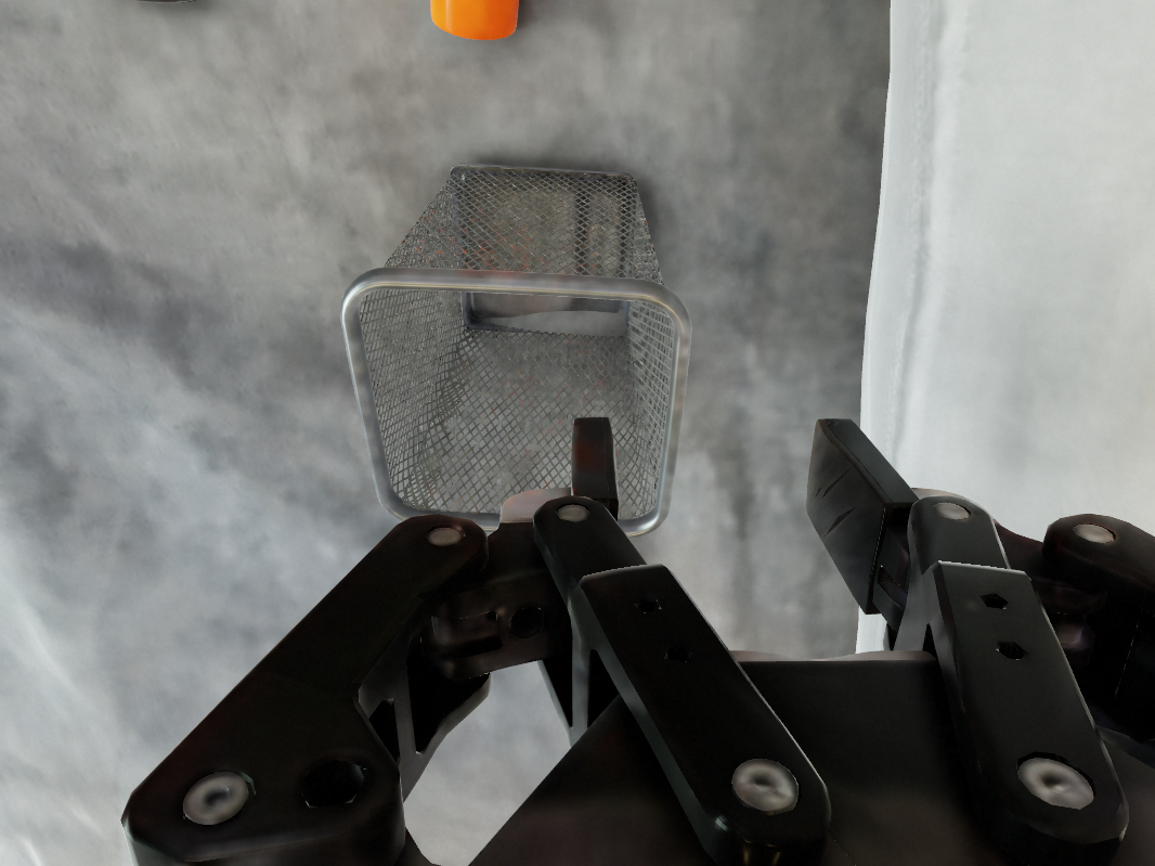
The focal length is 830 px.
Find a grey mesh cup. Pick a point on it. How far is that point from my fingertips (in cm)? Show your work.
Where the fingertips would meet: pixel (707, 460), depth ≈ 17.2 cm
Grey mesh cup: pixel (535, 250), depth ≈ 32.8 cm
Forward = object depth − fingertip depth = 32.8 − 17.2 = 15.6 cm
Right of the fingertips ≈ -4.6 cm
Down from the fingertips ≈ -7.7 cm
Straight-line distance = √(forward² + right² + down²) = √(15.6² + (-4.6)² + (-7.7)²) = 18.0 cm
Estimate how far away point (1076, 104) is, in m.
0.142
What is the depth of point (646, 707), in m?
0.082
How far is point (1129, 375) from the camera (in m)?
0.154
